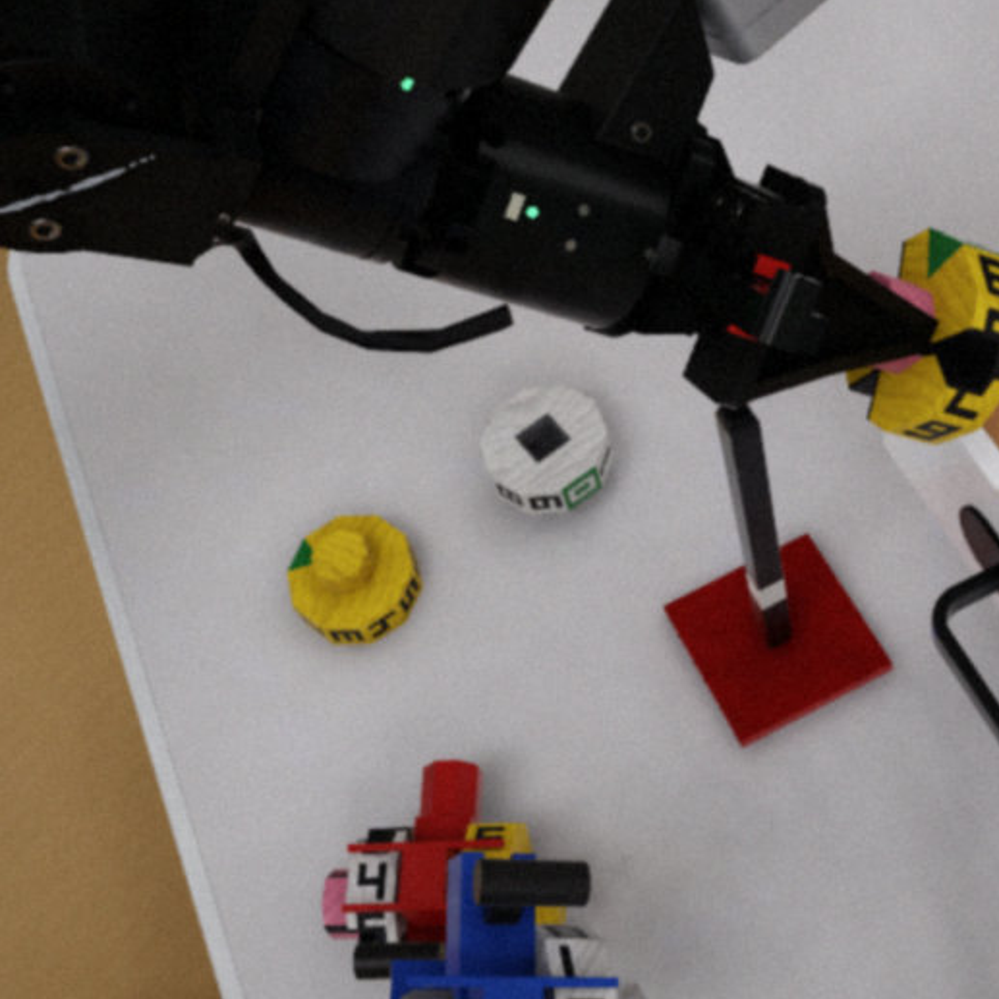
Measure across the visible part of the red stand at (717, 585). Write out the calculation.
Real size: about 7.6 cm
Edge pixels: (666, 614), (809, 536)
Apparent size = sqrt((809 - 666)^2 + (614 - 536)^2) = 163 px
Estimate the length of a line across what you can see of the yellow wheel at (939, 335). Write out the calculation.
Real size: about 6.1 cm
Edge pixels: (915, 440), (963, 239)
Apparent size = sqrt((963 - 915)^2 + (440 - 239)^2) = 207 px
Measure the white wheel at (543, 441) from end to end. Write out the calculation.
Real size: about 6.5 cm
Edge pixels: (526, 388), (566, 509)
Apparent size = sqrt((566 - 526)^2 + (509 - 388)^2) = 127 px
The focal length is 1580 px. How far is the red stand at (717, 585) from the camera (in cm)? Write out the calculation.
Distance from the camera = focal length * real size / apparent size = 1580 * 7.6 / 163 = 73.7 cm
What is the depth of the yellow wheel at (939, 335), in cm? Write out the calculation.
Distance from the camera = focal length * real size / apparent size = 1580 * 6.1 / 207 = 46.6 cm
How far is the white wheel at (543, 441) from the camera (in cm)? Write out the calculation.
Distance from the camera = focal length * real size / apparent size = 1580 * 6.5 / 127 = 80.9 cm
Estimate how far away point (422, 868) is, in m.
0.621
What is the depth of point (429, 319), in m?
0.854
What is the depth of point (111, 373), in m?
0.876
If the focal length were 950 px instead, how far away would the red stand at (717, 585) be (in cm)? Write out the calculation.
Distance from the camera = focal length * real size / apparent size = 950 * 7.6 / 163 = 44.3 cm
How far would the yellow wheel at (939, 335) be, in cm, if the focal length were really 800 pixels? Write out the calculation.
Distance from the camera = focal length * real size / apparent size = 800 * 6.1 / 207 = 23.6 cm
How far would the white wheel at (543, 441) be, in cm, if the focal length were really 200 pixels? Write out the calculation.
Distance from the camera = focal length * real size / apparent size = 200 * 6.5 / 127 = 10.2 cm
